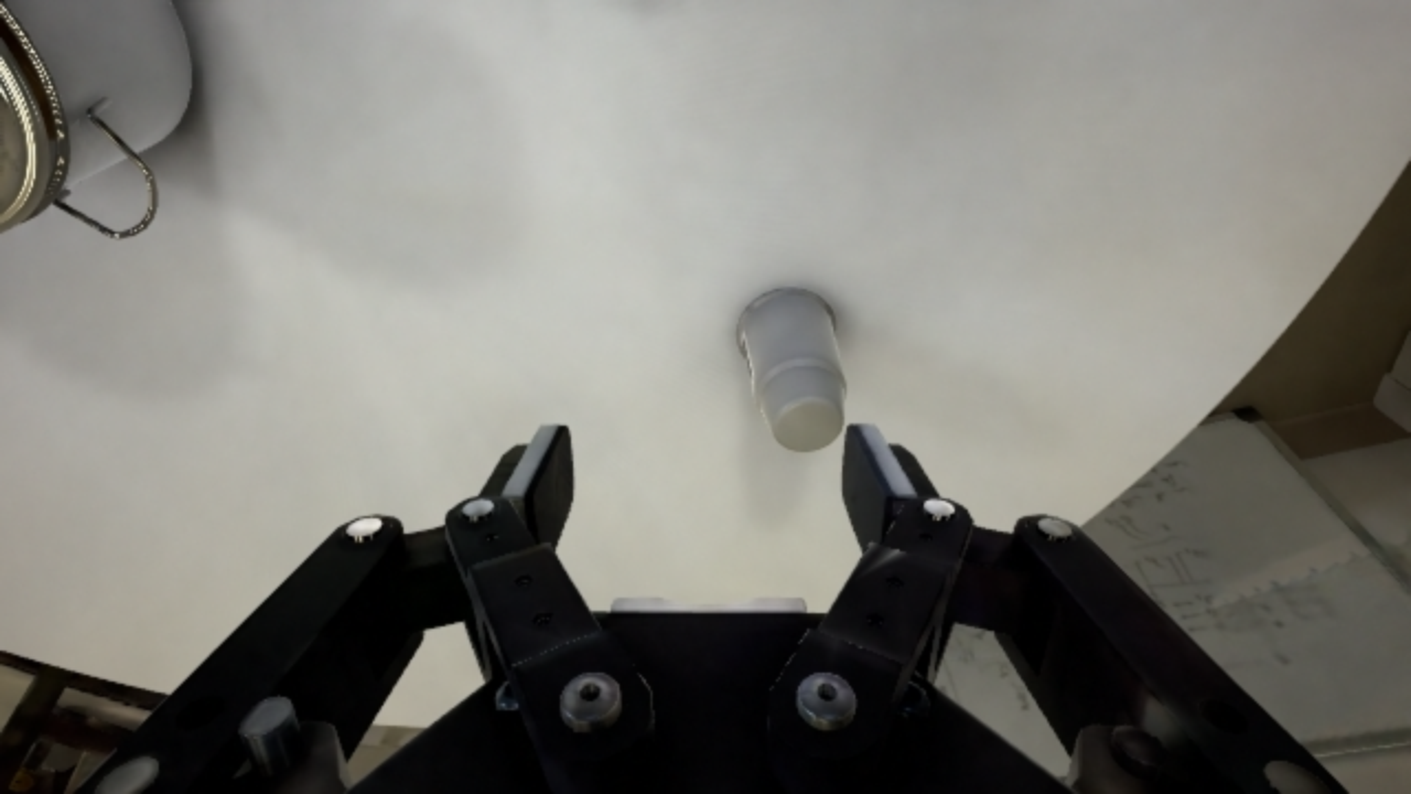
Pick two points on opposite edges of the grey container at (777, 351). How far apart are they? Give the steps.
Real span: about 3.8 cm
Edges: (751, 383), (839, 356)
Span in pixels = sqrt((839 - 751)^2 + (383 - 356)^2) = 92 px
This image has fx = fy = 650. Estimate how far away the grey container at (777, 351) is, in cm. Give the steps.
Distance = focal length * real span / span in pixels = 650 * 3.8 / 92 = 26.8 cm
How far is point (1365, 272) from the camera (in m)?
1.141
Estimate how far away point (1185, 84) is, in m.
0.247
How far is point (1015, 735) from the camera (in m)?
1.044
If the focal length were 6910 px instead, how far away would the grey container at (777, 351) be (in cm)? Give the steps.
Distance = focal length * real span / span in pixels = 6910 * 3.8 / 92 = 285.4 cm
